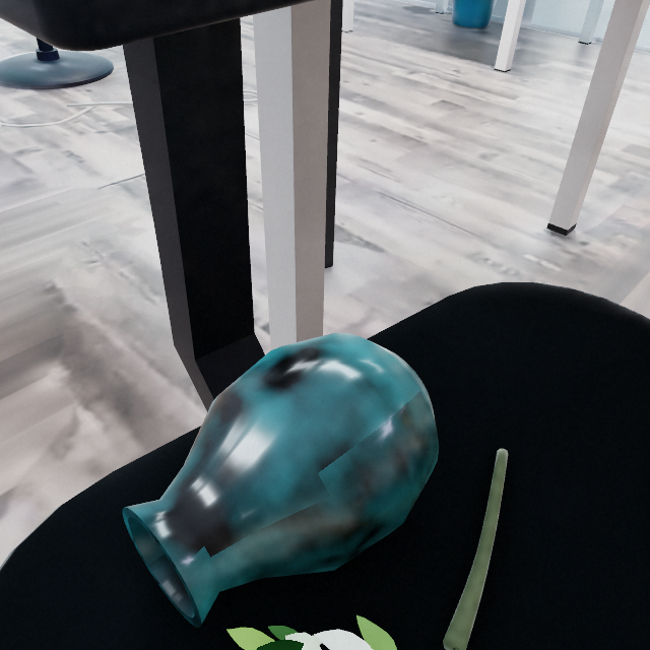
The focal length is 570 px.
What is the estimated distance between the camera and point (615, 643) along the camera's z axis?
9.31 inches

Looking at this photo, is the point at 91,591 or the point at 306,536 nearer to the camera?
the point at 306,536

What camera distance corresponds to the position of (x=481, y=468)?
302 mm

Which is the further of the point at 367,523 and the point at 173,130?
the point at 173,130

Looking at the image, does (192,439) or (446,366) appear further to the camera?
(446,366)

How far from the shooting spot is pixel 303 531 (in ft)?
0.663

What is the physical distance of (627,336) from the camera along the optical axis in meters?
0.393

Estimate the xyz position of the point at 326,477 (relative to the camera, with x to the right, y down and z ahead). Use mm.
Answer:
(1, 54, 201)

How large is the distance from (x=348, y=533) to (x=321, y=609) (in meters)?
0.057

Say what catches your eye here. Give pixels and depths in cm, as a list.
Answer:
- teal vase (354, 442): 20.8 cm

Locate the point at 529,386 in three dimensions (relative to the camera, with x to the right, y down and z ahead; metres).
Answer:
(0.126, 0.038, 0.352)

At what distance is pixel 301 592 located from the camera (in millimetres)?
248

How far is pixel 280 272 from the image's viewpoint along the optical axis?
2.163 feet

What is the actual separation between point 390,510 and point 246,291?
237 mm

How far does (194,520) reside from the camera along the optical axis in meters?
0.198

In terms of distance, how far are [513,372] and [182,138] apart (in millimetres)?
245

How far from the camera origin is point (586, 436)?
0.322 m

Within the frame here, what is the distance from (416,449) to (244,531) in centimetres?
7.3
